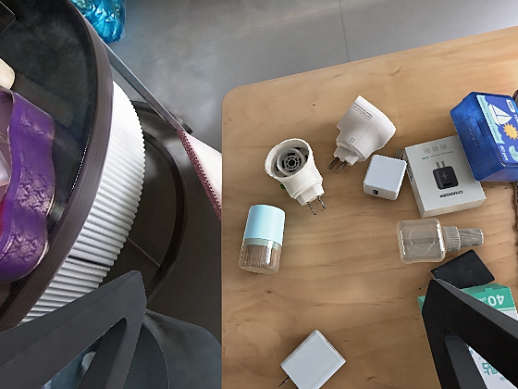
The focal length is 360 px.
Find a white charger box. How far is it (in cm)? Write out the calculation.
Position in the image: (439, 161)
Edge pixels: (432, 140), (454, 211)
Apparent size = √((454 − 432)² + (211 − 140)²) = 74 px
Real size ≈ 7.5 cm
Depth = focal length × real size ÷ apparent size = 360 × 7.5 ÷ 74 = 36.5 cm
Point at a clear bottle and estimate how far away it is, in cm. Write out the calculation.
Position in the image: (433, 242)
Edge pixels: (427, 218), (430, 261)
Apparent size = √((430 − 427)² + (261 − 218)²) = 43 px
Real size ≈ 4.1 cm
Depth = focal length × real size ÷ apparent size = 360 × 4.1 ÷ 43 = 34.3 cm
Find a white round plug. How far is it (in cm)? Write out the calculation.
Position in the image: (297, 161)
Edge pixels: (275, 145), (321, 194)
Apparent size = √((321 − 275)² + (194 − 145)²) = 67 px
Real size ≈ 7.2 cm
Depth = focal length × real size ÷ apparent size = 360 × 7.2 ÷ 67 = 38.7 cm
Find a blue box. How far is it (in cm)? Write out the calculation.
Position in the image: (504, 132)
Edge pixels: (472, 91), (513, 181)
Apparent size = √((513 − 472)² + (181 − 91)²) = 99 px
Real size ≈ 9.6 cm
Depth = focal length × real size ÷ apparent size = 360 × 9.6 ÷ 99 = 34.9 cm
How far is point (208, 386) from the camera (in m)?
0.623
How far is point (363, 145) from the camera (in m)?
0.380
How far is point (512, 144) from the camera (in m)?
0.335
